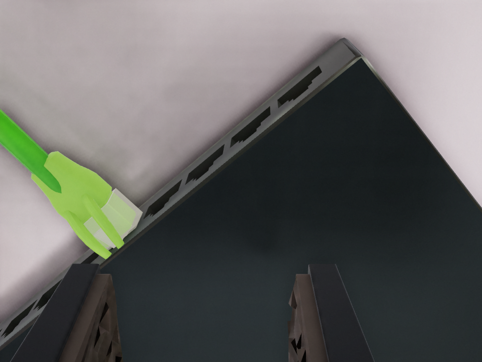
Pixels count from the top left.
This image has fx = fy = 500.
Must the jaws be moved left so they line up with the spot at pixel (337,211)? no
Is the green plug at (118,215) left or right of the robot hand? left
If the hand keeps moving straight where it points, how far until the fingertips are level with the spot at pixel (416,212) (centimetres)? roughly 3.6 cm
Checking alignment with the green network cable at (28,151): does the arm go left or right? left
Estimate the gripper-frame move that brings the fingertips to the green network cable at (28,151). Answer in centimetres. 4.2 cm left, 1.4 cm up, 4.3 cm forward
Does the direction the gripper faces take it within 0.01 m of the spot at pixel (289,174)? no
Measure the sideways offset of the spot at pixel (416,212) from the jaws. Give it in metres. 0.045 m right
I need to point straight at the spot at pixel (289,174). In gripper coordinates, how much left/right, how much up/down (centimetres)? 1.6 cm right, 1.2 cm up
